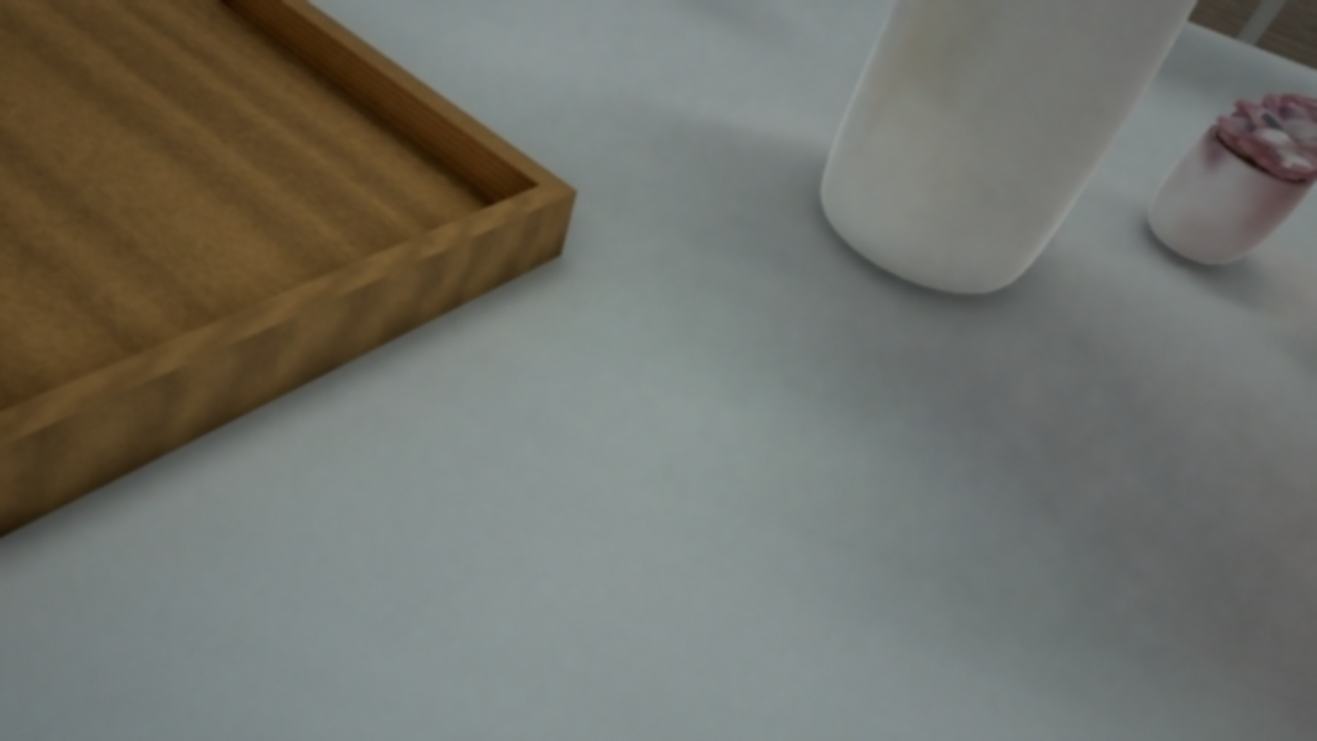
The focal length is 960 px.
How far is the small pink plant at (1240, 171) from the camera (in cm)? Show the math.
True size ≈ 4.9 cm
Edge pixels: (1202, 135), (1288, 217)
Apparent size = sqrt((1288 - 1202)^2 + (217 - 135)^2) = 119 px
Depth = focal length * true size / apparent size = 960 * 4.9 / 119 = 39.5 cm
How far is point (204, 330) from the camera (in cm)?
21.2
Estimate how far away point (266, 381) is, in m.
0.229
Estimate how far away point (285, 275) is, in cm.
25.6
